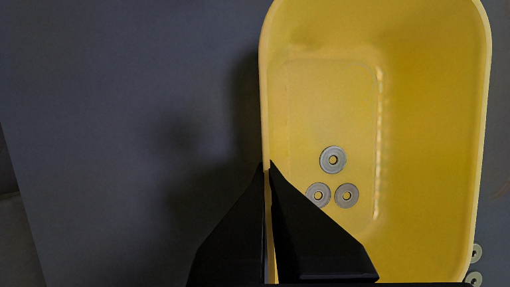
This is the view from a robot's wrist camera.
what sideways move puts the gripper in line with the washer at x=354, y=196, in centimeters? right: 10.8
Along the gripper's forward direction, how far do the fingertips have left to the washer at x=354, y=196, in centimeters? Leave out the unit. 2.3
